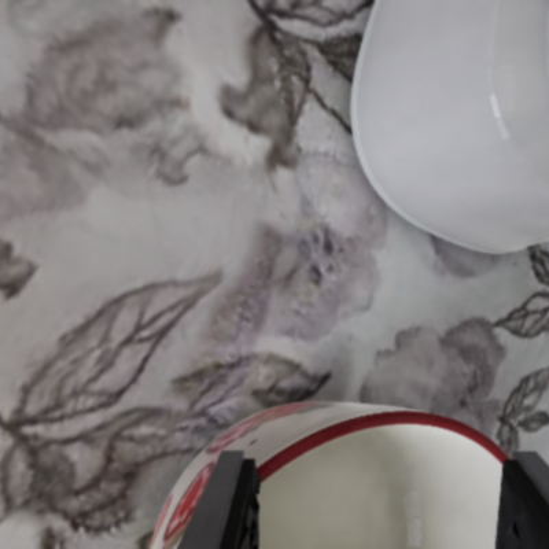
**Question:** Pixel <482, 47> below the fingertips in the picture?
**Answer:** No

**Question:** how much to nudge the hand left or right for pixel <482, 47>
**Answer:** Right 3 cm

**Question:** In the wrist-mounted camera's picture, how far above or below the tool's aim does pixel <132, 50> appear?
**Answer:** Up 9 cm

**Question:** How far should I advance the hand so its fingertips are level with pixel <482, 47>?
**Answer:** Approximately 6 cm

